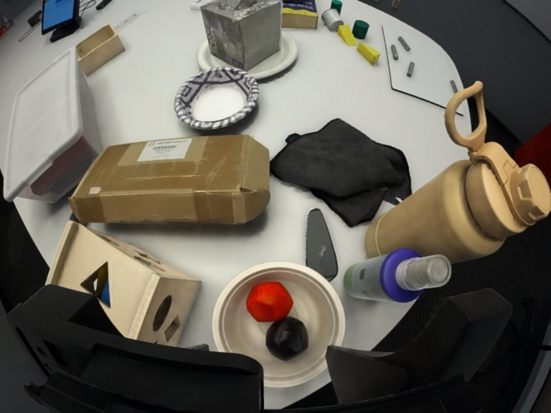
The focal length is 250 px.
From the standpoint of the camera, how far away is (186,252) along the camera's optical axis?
34.3 centimetres

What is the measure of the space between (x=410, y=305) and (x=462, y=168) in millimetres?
244

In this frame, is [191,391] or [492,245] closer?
[191,391]

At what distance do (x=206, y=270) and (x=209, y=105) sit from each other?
292mm

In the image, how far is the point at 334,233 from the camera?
355mm

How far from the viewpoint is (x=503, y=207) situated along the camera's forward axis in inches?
4.80

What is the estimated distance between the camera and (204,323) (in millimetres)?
312

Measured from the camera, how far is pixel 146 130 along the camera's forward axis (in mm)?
411

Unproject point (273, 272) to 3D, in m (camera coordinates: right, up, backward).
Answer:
(-0.002, -0.078, -0.289)

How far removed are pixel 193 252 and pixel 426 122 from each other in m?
0.498

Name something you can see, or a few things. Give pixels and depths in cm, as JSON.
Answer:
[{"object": "patterned paper bowl", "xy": [237, 99], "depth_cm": 42.9}, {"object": "black ball", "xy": [293, 343], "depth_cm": 26.2}, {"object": "gray tissue box", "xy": [226, 31], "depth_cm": 37.3}, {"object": "small white board", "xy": [436, 71], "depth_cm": 47.9}, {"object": "brown cardboard box", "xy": [225, 171], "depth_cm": 29.5}, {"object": "black cloth", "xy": [333, 163], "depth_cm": 35.2}]

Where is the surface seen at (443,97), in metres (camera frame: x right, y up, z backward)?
(0.388, 0.252, -0.448)

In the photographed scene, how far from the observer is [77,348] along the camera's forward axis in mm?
29

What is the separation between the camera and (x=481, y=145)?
0.463 ft

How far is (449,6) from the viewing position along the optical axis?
0.961m

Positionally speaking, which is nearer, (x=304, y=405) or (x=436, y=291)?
(x=304, y=405)

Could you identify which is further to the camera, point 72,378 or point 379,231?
point 379,231
